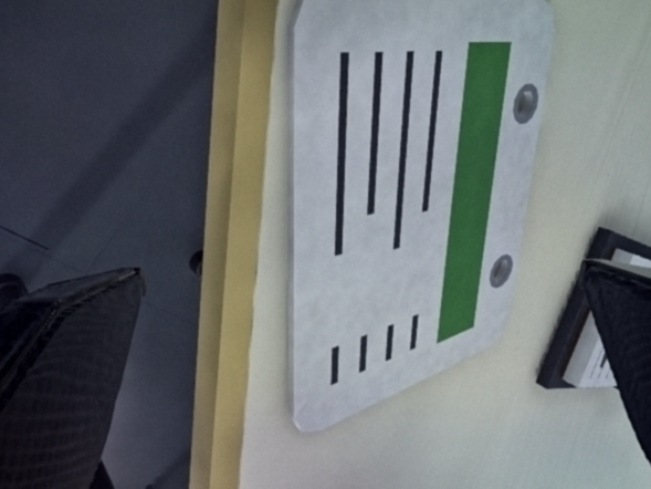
How much left-right adjustment before the fingers are lined up with the white rectangular card @ (427,187)? [cm] A rough figure will do.
right 2
How much left-right adjustment before the fingers are lined up with the holder @ (553,381)? [cm] A rough figure will do.
right 8
From the wrist camera view, how far is the spot at (353,204) from the fingertips? [cm] A rough figure will do. Leave out the unit.
4
would 10 centimeters of forward travel leave the gripper short of the white rectangular card @ (427,187)
Reply YES or NO.
NO
Going 20 centimeters along the direction the fingers point: short of the holder @ (553,381) still? Reply YES or NO.
NO
